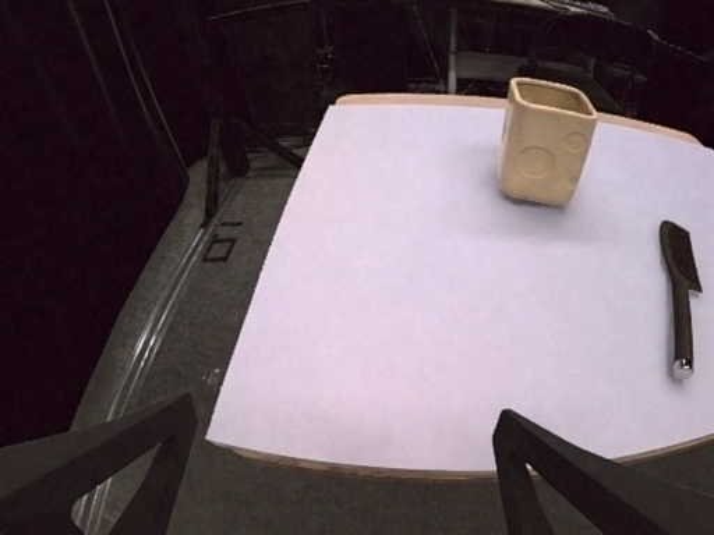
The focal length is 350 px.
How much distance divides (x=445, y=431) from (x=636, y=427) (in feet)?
0.480

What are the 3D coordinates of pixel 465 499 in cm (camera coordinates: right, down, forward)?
(24.6, 52.9, 65.2)

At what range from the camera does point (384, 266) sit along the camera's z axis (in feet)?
0.967

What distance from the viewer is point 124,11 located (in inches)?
33.92

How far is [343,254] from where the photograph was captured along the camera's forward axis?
30.7cm

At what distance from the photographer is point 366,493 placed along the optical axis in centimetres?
68.8

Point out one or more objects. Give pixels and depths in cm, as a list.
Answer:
- dark brown comb (678, 251): 26.3 cm
- beige square cup (550, 158): 28.2 cm

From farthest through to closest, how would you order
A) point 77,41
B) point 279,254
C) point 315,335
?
point 77,41, point 279,254, point 315,335

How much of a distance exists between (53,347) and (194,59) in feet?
3.602

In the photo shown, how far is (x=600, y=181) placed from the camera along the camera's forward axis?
1.159 ft

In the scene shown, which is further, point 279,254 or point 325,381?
point 279,254

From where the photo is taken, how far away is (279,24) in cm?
120.7

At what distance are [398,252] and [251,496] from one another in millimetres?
745

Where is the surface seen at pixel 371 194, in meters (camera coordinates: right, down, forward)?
(0.015, -0.076, 0.360)

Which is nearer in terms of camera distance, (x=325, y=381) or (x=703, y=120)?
(x=325, y=381)

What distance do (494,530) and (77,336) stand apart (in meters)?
1.177

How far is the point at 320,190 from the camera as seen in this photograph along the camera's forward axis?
1.219ft

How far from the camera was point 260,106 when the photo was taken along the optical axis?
1544 mm
